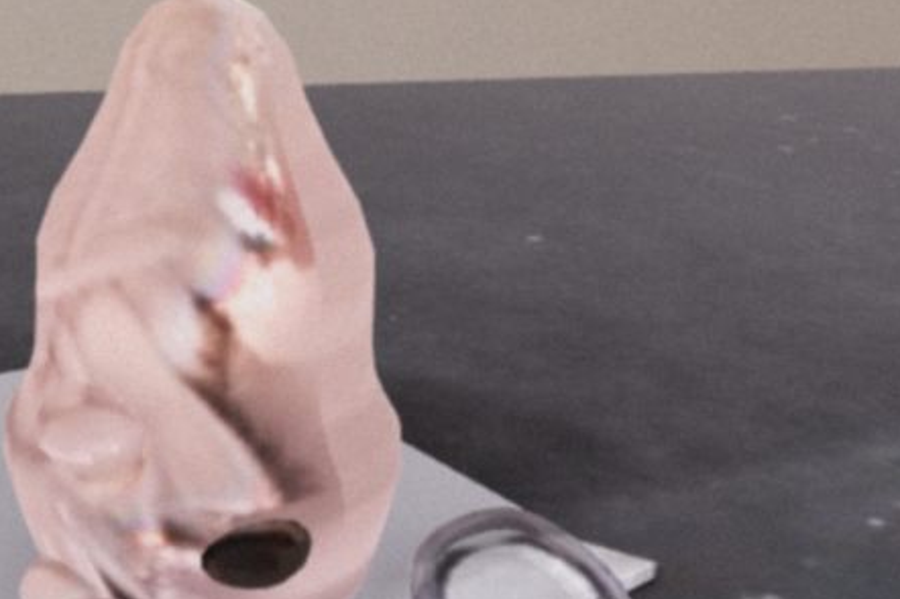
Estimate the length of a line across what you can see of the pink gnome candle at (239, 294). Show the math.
True size: about 4.4 cm
Edges: (36, 294), (372, 294)
Apparent size = 372 - 36 = 336 px
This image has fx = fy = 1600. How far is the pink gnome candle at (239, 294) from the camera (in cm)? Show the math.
Distance = focal length * true size / apparent size = 1600 * 4.4 / 336 = 21.0 cm
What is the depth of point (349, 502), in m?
0.21
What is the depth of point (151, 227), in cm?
19.7
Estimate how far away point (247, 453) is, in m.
0.20
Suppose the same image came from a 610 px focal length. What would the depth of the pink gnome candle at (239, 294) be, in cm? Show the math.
Distance = focal length * true size / apparent size = 610 * 4.4 / 336 = 8.0 cm
